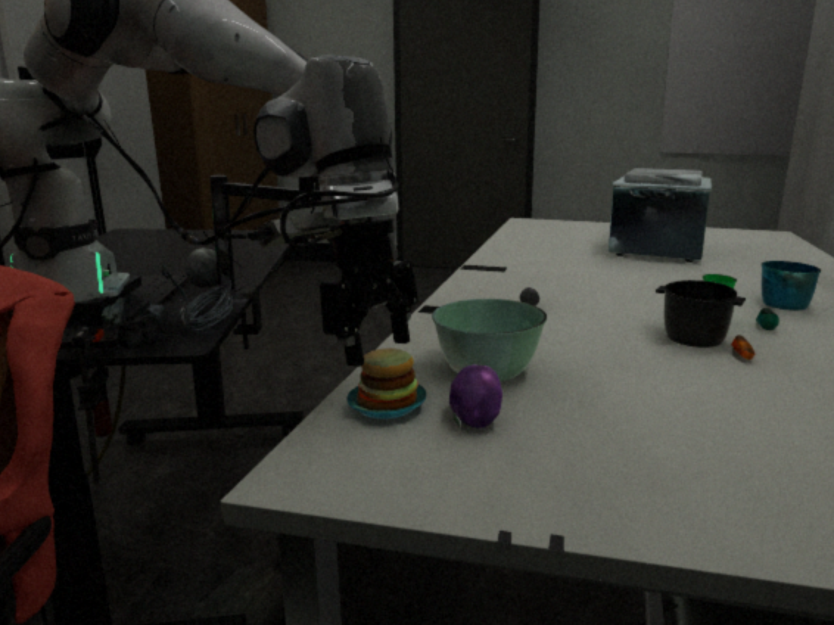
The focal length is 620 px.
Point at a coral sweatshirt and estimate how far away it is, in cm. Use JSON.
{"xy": [41, 345], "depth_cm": 72.0}
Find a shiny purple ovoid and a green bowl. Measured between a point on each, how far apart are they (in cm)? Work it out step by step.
Shiny purple ovoid: at (482, 394), depth ~ 71.2 cm
Green bowl: at (491, 338), depth ~ 80.9 cm
Difference in the image plane ~ 5.6 cm
Depth difference = 80.9 - 71.2 = 9.7 cm
Distance = sqrt(difference in the image plane**2 + depth difference**2) = sqrt(5.6**2 + 9.7**2) = 11.2 cm
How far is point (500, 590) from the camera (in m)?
1.560
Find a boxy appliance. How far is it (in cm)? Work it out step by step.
Location: (669, 221)
Opposite edges: (611, 209), (707, 217)
Span in the image = sqrt((707 - 611)**2 + (217 - 209)**2) = 96 px
Physical span ~ 23.9 cm
Distance from the camera = focal length * physical span / span in the image = 620 * 23.9 / 96 = 154.4 cm
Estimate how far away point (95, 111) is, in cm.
110.8
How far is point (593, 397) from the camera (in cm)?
82.0
